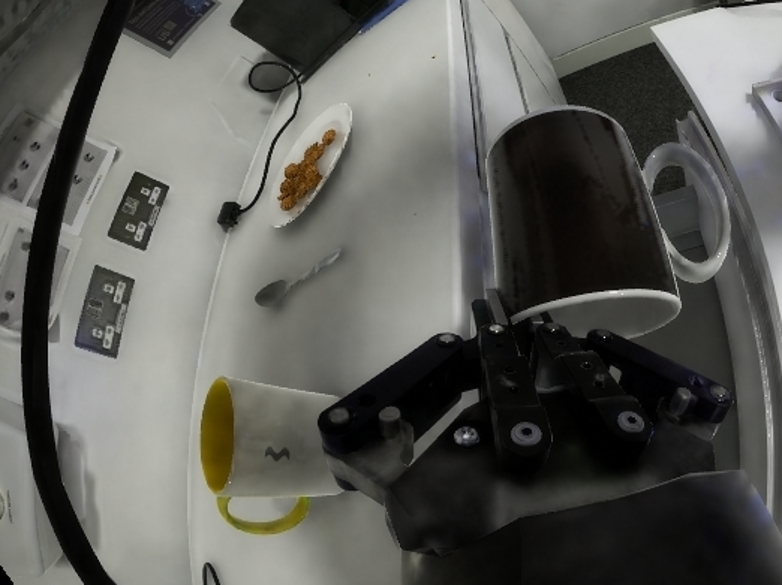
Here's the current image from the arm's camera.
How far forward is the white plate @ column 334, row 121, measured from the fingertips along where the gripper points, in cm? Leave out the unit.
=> 33.1
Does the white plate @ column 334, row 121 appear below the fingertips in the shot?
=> no
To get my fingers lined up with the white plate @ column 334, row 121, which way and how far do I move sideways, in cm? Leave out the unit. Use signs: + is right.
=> -17.0
